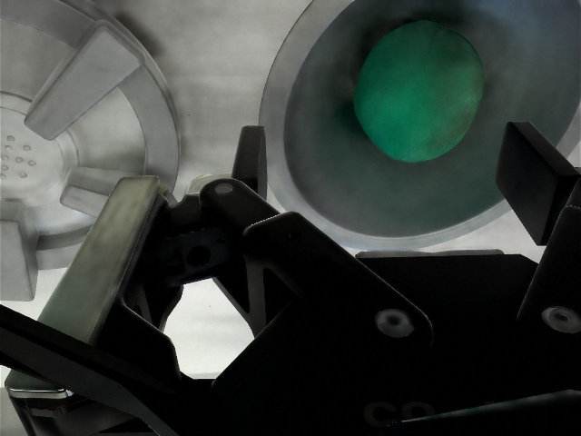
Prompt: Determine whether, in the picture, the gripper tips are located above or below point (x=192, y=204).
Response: Above

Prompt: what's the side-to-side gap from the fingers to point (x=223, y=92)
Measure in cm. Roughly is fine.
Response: 6 cm left

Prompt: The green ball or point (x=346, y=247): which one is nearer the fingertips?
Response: The green ball

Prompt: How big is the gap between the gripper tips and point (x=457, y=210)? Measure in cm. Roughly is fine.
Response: 14 cm

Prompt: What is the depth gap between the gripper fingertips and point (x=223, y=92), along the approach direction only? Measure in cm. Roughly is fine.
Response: 4 cm

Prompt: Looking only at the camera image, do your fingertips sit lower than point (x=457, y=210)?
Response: No

